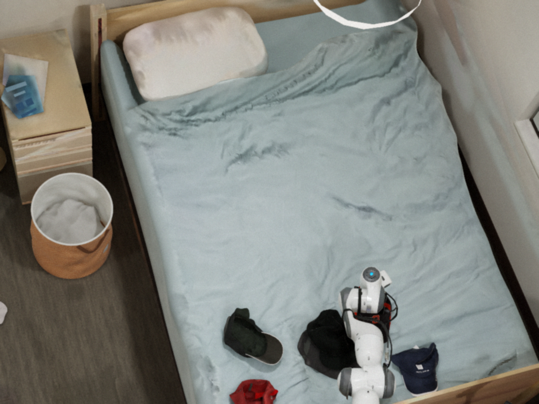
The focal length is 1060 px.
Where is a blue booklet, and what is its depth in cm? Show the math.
Location: (27, 100)
Opposite edges: (1, 100), (38, 91)
Size in pixels = √((38 − 1)² + (100 − 91)²) = 38 px
Actual size ≈ 17.6 cm
Depth = focal length × actual size / size in pixels = 1060 × 17.6 / 38 = 490.9 cm
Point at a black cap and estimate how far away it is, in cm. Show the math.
Location: (244, 333)
Opposite edges: (227, 317), (274, 364)
Size in pixels = √((274 − 227)² + (364 − 317)²) = 66 px
Actual size ≈ 27.6 cm
Depth = focal length × actual size / size in pixels = 1060 × 27.6 / 66 = 443.3 cm
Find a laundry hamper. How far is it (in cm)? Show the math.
Location: (85, 215)
Opposite edges: (31, 224), (112, 226)
Size in pixels = √((112 − 31)² + (226 − 224)²) = 81 px
Actual size ≈ 38.2 cm
Depth = focal length × actual size / size in pixels = 1060 × 38.2 / 81 = 499.9 cm
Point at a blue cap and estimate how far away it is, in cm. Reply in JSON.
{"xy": [413, 376], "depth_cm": 444.3}
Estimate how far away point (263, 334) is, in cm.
448.9
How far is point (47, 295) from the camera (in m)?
5.271
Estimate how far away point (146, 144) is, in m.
4.813
